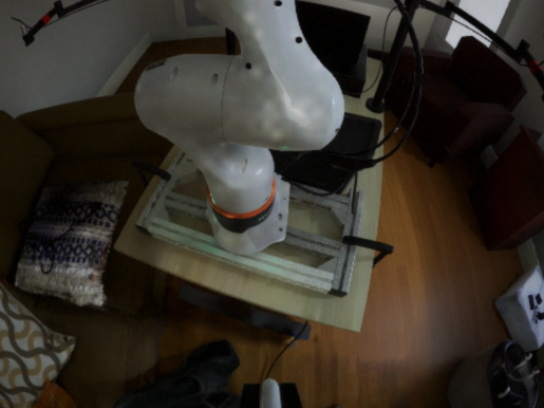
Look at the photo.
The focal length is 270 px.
Along the camera's viewing axis, the wavy patterned pillow at (24, 359) is 46.8 cm out.
Along the camera's viewing axis, the orange packet at (62, 407) is 49.5 cm out.
Along the camera's viewing axis, the patterned woven furnishing at (79, 247) is 68.8 cm out.
Along the camera's viewing axis, the surface at (454, 332) is 114.4 cm out.
Along the camera's viewing axis, the surface at (436, 281) is 130.8 cm out.
Along the camera's viewing axis, the surface at (407, 400) is 96.2 cm out.
Measured from the camera, the surface at (74, 197) is 78.2 cm away.
